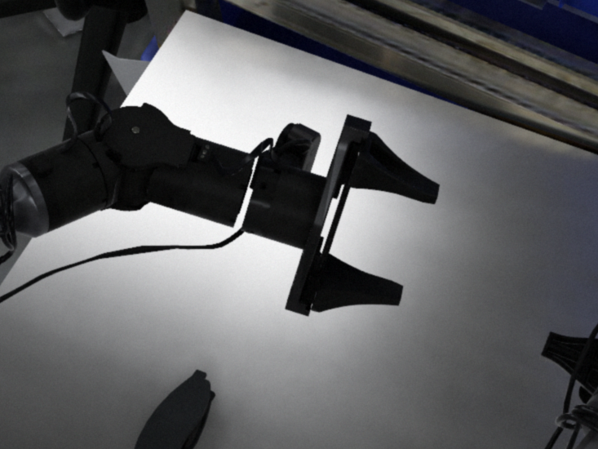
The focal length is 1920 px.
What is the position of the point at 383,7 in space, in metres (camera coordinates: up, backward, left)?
(0.200, -1.776, -0.078)

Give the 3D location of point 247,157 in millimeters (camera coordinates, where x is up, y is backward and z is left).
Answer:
(47, -1371, 37)

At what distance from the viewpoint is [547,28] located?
7.759 ft

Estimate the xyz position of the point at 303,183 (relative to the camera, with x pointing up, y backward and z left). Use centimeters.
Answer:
(3.0, -141.4, -0.3)

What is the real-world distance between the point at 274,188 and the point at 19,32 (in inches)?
62.18

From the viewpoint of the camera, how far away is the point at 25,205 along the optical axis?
1.370 metres

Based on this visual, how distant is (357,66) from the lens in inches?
94.31

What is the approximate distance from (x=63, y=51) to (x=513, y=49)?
4.199 ft

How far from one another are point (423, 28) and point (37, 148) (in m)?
1.137

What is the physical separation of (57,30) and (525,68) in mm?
1303

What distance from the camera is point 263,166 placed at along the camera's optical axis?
1.416 metres

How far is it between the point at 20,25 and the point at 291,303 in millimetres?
1556

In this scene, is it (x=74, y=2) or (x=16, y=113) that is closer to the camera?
(x=74, y=2)

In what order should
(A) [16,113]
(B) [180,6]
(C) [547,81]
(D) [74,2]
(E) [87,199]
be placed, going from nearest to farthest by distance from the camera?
(E) [87,199] → (C) [547,81] → (B) [180,6] → (D) [74,2] → (A) [16,113]

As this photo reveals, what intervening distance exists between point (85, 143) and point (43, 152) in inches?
1.21

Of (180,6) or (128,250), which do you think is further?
(180,6)

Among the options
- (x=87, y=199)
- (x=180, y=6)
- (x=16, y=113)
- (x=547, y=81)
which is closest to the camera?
(x=87, y=199)

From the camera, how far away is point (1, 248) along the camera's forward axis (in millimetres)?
2706

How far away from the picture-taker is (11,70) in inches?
113.15

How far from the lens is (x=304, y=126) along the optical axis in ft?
4.880

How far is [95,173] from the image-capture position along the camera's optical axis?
1.391 meters

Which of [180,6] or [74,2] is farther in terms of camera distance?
[74,2]

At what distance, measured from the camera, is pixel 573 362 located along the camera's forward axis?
4.775 ft
